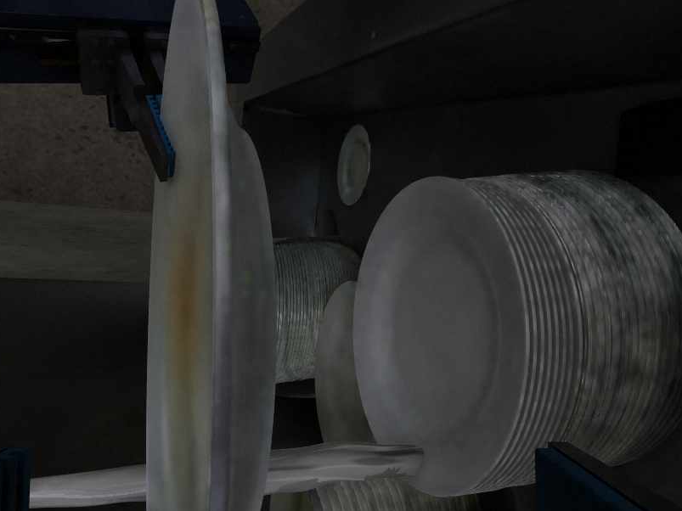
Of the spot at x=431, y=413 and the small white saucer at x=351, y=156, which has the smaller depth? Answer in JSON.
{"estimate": "spot at x=431, y=413"}

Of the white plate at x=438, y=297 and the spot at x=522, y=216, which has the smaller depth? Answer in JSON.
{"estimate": "spot at x=522, y=216"}

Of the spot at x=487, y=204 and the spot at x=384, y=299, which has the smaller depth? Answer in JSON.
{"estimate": "spot at x=487, y=204"}

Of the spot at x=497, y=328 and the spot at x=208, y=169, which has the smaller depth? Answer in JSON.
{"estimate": "spot at x=208, y=169"}

